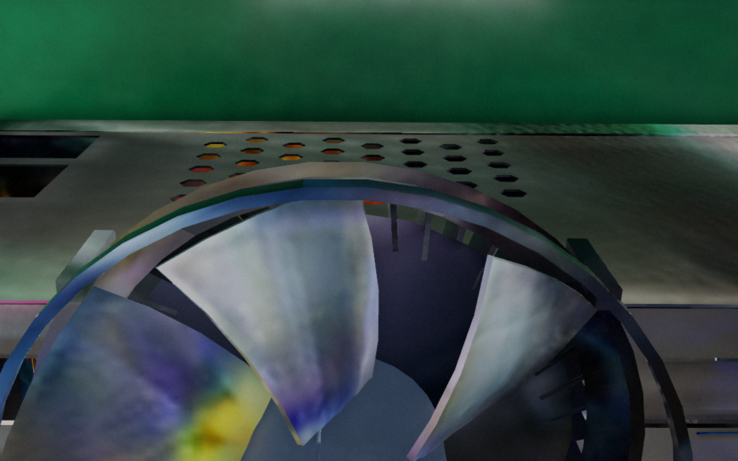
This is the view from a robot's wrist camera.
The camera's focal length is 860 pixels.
**Which is nearer to the camera, would you say: the spot at <220, 210> or the spot at <233, 129>?**
spot at <220, 210>

**how far away is the spot at <483, 385> from the camera in this shot
Report lengths in cm. Digits only.**
10.6

**Please tell me the depth of the spot at <453, 401> as seen from the camera. Report lengths in cm. Digits only.**
10.4

**Please report the distance between the lens and the spot at <563, 130>. Report lengths in cm. Digits only.**
35.5

**Tell me the distance from the viewpoint to the spot at <117, 271>. Report lengths in cm. Digits only.**
11.7

**depth of the spot at <611, 276>
Report lengths in cm. Digits only.**
10.7

